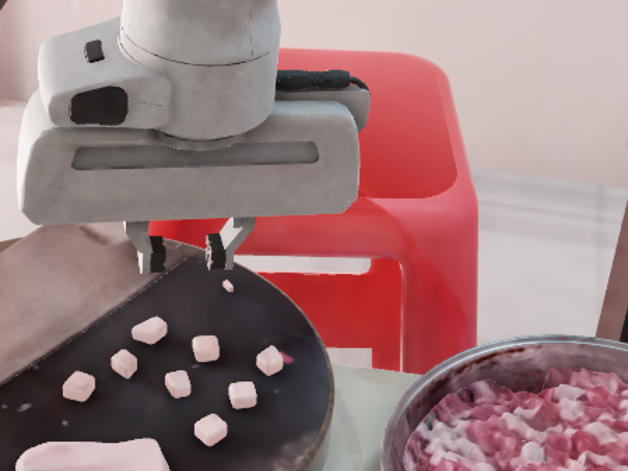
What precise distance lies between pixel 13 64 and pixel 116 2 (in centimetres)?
19.7

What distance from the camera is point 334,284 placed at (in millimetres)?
1579

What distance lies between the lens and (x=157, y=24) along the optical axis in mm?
764

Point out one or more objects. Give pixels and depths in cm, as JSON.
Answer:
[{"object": "steel cleaver", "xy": [102, 269], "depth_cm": 100.0}]

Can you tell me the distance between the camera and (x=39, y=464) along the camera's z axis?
32.71 inches

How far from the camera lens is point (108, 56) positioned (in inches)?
31.16

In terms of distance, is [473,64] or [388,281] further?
[473,64]

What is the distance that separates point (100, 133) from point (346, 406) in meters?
0.274

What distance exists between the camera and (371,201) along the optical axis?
116.1cm

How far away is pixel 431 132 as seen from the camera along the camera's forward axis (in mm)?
1252

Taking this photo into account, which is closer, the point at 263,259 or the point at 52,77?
the point at 52,77

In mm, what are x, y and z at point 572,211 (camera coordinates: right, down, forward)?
(359, -33, 1987)

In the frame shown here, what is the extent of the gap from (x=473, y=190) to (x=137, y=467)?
46.3cm

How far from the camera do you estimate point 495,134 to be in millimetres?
2028

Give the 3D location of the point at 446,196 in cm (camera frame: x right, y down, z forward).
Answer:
(10.9, -3.2, 117.4)

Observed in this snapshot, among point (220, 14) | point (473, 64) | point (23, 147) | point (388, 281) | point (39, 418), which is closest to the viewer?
point (220, 14)

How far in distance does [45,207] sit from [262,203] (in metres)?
0.127

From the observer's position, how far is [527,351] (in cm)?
95.7
